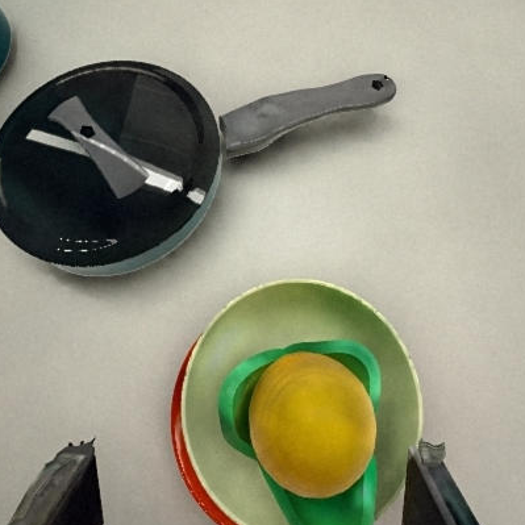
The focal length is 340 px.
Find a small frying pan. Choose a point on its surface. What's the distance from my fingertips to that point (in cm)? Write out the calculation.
Where the fingertips would meet: at (253, 453), depth ~ 9.3 cm
Small frying pan: at (257, 124), depth ~ 18.0 cm
Ahead = object depth - fingertip depth = 18.0 - 9.3 = 8.7 cm
Right of the fingertips ~ -0.2 cm
Down from the fingertips ~ -11.5 cm
Distance = sqrt(ahead**2 + right**2 + down**2) = sqrt(8.7**2 + (-0.2)**2 + (-11.5)**2) = 14.4 cm
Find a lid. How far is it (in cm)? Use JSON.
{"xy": [86, 155], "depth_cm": 15.9}
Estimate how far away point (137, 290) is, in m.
0.175
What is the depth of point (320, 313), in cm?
14.5
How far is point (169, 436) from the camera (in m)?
0.153
